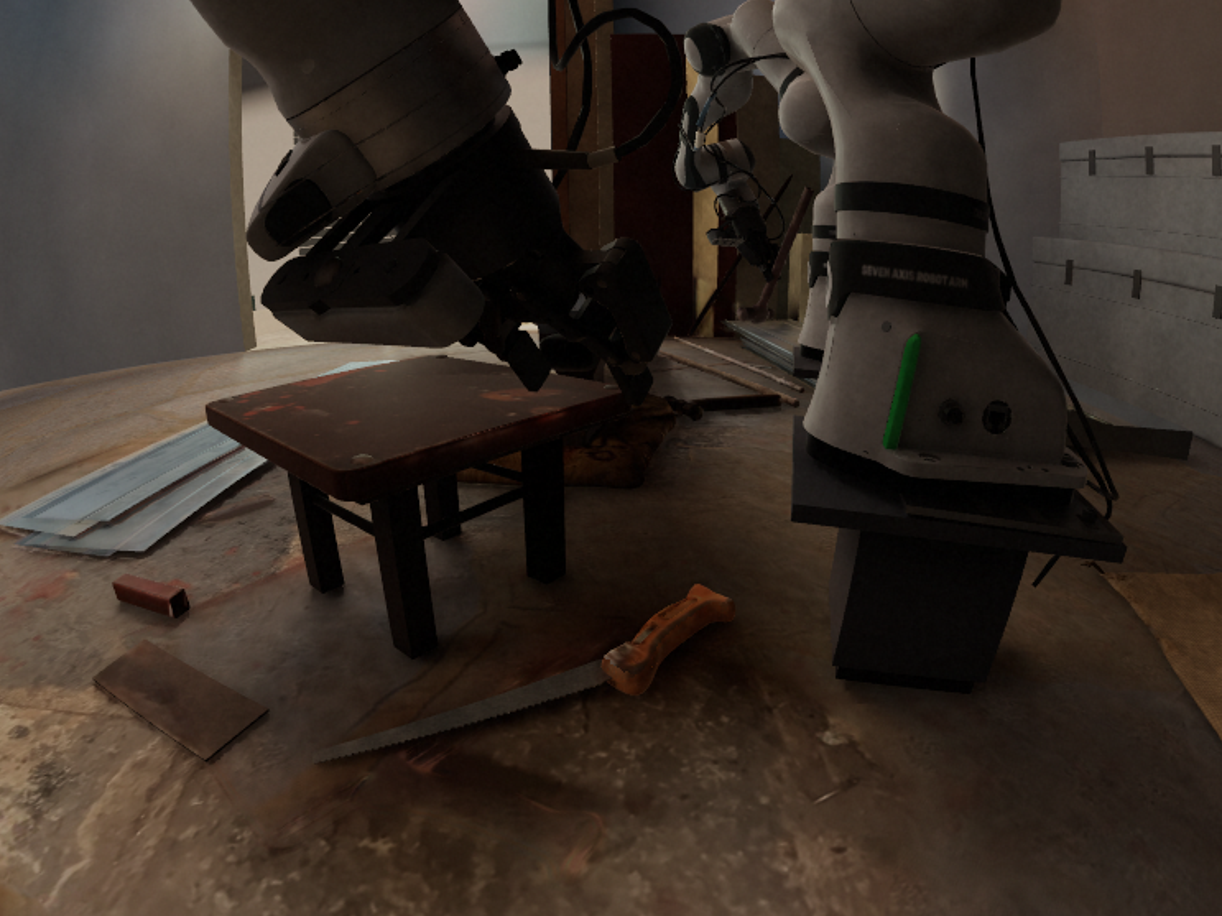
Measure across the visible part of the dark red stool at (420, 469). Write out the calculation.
Physical span: about 31.2 cm
Opposite edges: (299, 538), (582, 378)
Span in pixels = sqrt((582 - 299)^2 + (538 - 378)^2) = 325 px
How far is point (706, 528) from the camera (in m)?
0.732
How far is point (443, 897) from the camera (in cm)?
30.0
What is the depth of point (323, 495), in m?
0.577
